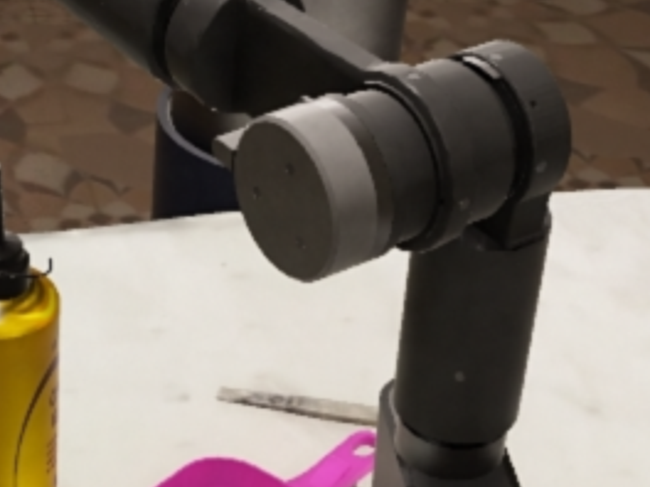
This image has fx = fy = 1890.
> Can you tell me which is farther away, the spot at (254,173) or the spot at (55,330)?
the spot at (55,330)
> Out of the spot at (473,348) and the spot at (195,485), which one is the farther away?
the spot at (195,485)
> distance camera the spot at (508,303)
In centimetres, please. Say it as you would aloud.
sixty-seven centimetres
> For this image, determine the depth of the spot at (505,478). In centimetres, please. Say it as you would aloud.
seventy-two centimetres
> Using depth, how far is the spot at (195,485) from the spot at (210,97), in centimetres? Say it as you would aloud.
thirty-nine centimetres
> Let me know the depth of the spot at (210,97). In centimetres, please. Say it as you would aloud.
sixty-nine centimetres
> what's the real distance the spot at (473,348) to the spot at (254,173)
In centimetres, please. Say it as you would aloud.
twelve centimetres
